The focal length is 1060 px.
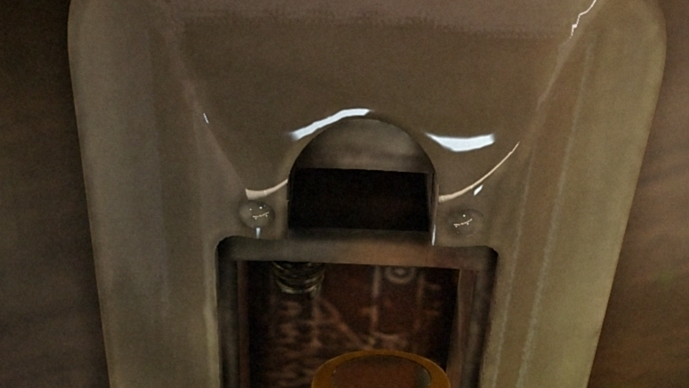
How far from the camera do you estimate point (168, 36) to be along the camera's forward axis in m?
0.081

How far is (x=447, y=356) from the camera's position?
4.39 inches

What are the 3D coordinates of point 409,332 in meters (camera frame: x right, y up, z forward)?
(0.007, -0.014, 0.110)

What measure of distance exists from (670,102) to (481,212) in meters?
0.034

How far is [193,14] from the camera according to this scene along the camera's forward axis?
3.18 inches

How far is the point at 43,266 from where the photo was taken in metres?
0.121

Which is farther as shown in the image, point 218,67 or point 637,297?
point 637,297

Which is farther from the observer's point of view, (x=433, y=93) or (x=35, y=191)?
(x=35, y=191)

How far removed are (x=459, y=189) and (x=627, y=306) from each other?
0.159ft

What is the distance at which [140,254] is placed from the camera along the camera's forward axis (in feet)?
0.319

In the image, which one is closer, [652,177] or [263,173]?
[263,173]

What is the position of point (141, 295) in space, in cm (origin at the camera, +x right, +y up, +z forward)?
(-1.9, -1.0, 10.0)

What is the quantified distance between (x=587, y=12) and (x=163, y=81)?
0.109 feet

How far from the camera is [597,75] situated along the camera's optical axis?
85mm

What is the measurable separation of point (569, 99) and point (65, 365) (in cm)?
7.4

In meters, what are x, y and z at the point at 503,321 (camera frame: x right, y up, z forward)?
(0.014, -0.011, 0.094)

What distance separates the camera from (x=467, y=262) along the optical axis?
3.62 inches

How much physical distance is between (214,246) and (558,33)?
33mm

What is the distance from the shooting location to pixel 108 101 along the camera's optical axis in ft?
0.290

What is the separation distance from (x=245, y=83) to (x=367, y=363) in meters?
0.023

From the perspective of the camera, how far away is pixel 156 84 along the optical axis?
85 millimetres
